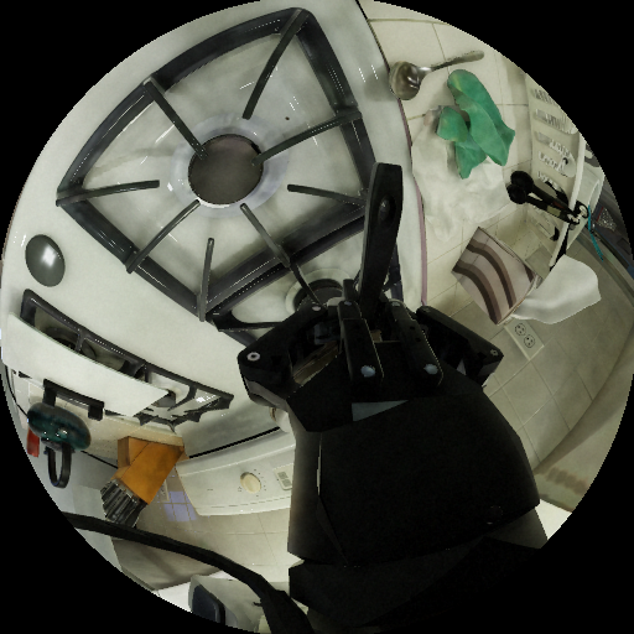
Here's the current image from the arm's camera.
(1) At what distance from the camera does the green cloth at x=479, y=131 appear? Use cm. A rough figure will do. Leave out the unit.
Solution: 12
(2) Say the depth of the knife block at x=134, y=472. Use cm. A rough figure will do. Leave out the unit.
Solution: 37
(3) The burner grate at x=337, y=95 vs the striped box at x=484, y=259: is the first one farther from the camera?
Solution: No.
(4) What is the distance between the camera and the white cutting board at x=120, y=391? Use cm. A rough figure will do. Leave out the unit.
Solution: 25
